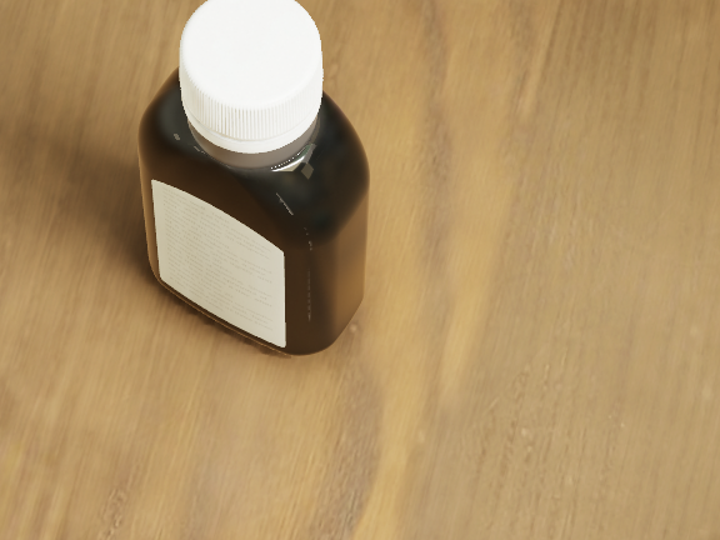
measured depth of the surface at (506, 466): 33.7 inches
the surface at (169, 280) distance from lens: 34.0 inches
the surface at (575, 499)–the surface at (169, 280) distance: 4.2 inches
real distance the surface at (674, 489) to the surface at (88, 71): 6.9 inches
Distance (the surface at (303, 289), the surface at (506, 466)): 2.7 inches
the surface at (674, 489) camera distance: 33.7 inches
